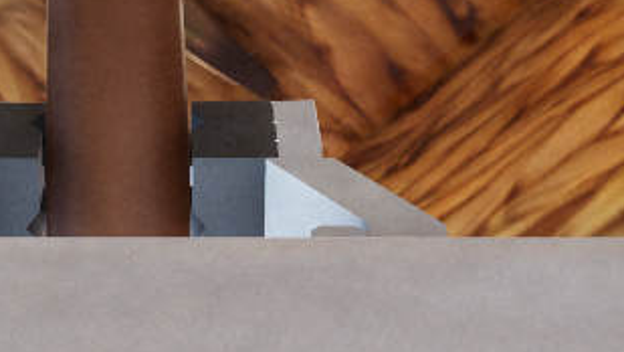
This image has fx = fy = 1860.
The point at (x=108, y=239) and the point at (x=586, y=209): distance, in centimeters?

21.6

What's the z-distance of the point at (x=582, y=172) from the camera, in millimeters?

382

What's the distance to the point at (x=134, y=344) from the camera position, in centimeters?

15.4

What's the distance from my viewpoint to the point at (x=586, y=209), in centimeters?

37.4

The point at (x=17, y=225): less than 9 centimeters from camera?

no

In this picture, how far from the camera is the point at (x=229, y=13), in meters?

0.455

